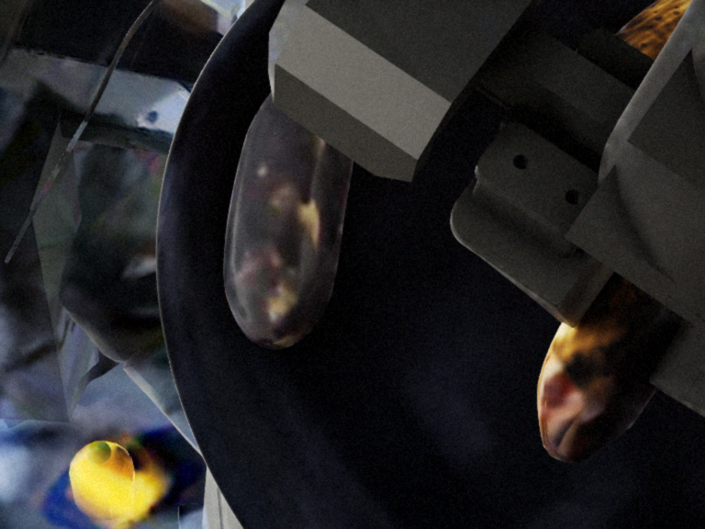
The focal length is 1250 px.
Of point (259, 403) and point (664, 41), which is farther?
point (664, 41)

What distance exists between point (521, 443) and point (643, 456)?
0.035m

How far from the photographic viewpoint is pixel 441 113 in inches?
9.04

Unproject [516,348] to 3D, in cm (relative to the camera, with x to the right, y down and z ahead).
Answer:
(4.7, 2.4, 36.0)

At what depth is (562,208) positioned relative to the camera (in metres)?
0.237

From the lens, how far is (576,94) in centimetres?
23.7

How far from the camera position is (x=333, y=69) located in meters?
0.235

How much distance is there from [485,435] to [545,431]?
1.89 inches

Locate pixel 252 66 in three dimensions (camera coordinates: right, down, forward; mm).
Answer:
(-30, -60, 381)

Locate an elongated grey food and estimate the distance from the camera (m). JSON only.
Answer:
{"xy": [305, 227], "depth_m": 0.338}

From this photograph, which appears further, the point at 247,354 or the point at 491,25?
the point at 247,354

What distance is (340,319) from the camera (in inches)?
14.02

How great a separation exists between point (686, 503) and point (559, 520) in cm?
3.7

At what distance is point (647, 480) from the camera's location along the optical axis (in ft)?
1.135

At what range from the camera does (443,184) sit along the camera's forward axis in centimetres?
38.3

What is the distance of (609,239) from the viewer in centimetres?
21.7

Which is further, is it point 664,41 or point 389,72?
point 664,41

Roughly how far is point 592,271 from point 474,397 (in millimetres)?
90
